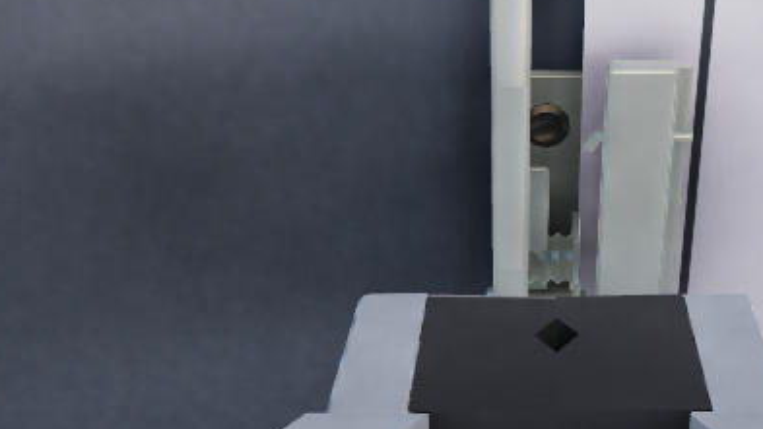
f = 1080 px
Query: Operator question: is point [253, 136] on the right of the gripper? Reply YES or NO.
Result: NO
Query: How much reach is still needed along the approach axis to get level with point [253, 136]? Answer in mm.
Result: 75
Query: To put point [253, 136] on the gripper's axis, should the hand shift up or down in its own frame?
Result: down
